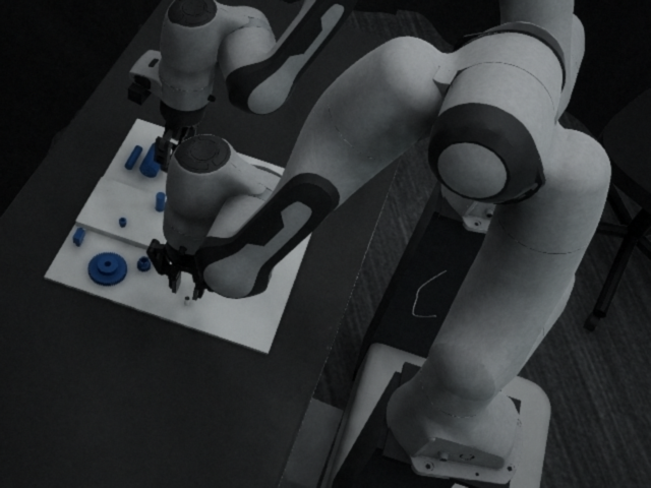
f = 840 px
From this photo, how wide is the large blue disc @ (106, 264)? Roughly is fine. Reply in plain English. I'd estimate 6 cm.
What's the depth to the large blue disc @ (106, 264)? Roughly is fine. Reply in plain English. 139 cm, roughly.
